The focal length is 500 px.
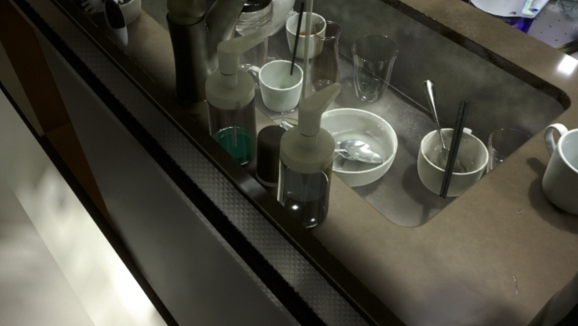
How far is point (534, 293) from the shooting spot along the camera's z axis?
548 millimetres

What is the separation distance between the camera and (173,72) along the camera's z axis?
2.581ft

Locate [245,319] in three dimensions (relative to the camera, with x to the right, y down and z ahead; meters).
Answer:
(-0.063, 0.227, 0.725)

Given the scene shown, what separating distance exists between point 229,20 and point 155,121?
0.174 meters

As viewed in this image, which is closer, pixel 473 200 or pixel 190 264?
pixel 473 200

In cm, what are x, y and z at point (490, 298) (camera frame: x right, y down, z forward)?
(21.7, 14.6, 54.2)

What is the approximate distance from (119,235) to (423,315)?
1.110 metres

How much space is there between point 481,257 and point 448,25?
0.481m

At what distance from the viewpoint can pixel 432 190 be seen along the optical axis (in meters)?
0.859

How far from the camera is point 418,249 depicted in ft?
1.907

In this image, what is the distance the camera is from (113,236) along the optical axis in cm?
165.8

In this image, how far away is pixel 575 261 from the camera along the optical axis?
57.7 centimetres

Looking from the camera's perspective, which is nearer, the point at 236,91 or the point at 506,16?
the point at 236,91

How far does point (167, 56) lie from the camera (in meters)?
0.815

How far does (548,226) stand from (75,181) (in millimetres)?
1619

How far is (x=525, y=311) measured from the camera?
533 millimetres

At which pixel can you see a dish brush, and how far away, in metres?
(108, 2), 0.786 metres

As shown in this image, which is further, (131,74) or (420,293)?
(131,74)

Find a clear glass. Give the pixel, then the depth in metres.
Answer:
(376, 53), 1.017 metres
